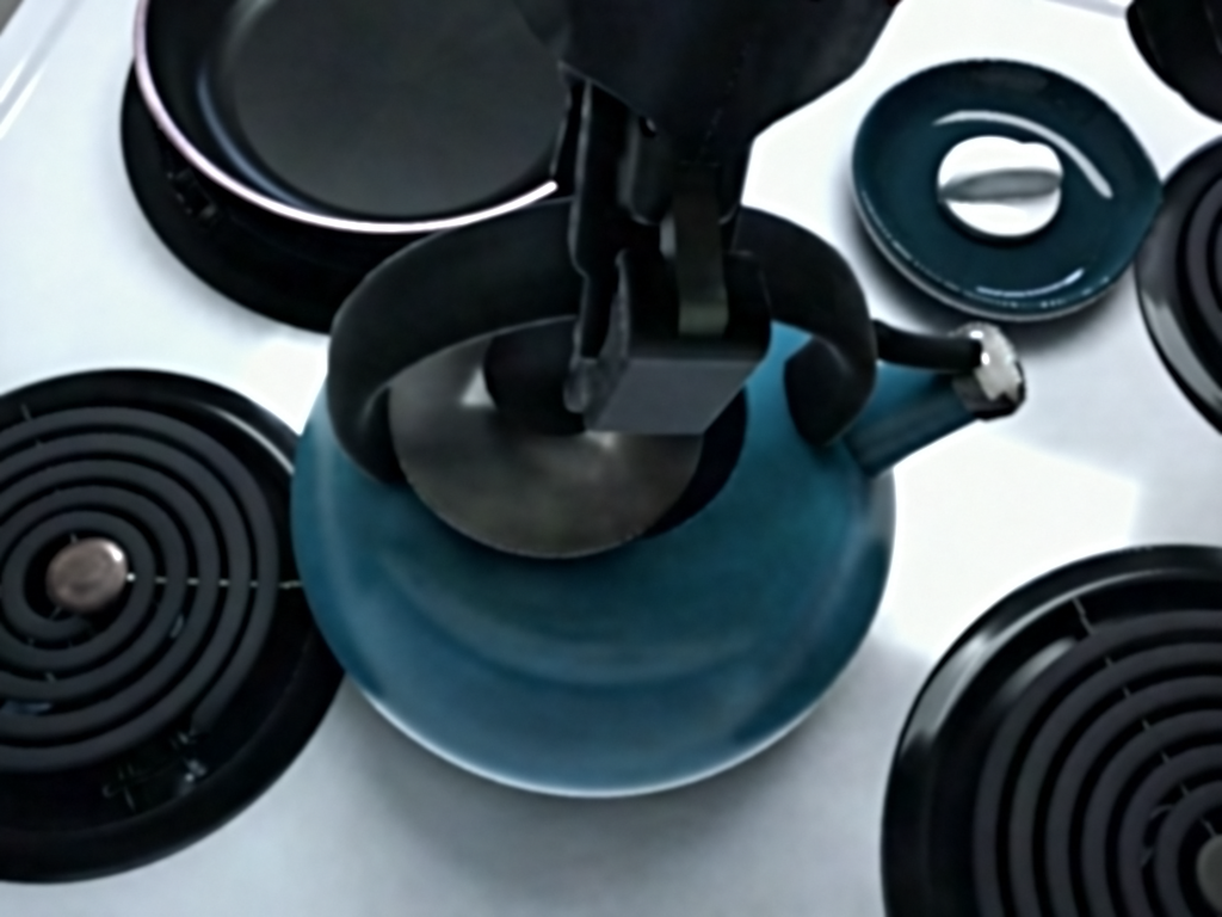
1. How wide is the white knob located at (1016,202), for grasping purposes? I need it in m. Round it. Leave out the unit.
0.05
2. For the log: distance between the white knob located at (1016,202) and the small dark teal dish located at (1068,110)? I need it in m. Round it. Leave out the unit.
0.06
